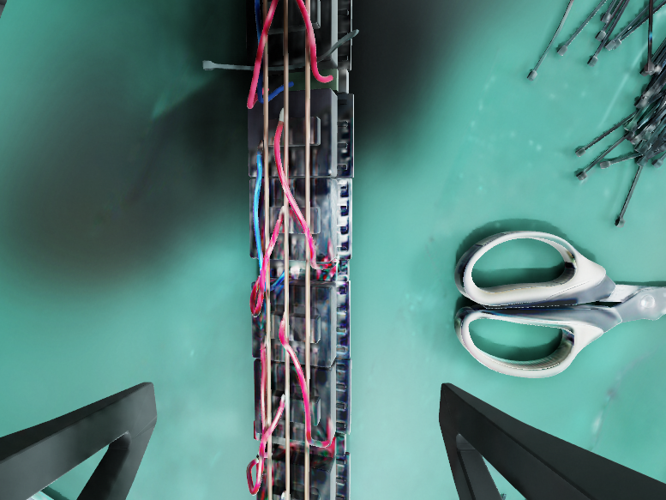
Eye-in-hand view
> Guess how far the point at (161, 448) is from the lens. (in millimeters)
about 229mm
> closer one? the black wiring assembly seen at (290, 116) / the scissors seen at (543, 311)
the black wiring assembly
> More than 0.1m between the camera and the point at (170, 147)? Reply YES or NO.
YES
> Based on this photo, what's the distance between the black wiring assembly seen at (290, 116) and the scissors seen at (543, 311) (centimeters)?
about 17.8cm
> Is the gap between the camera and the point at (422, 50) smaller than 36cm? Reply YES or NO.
YES
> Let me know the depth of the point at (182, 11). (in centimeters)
about 19.0cm
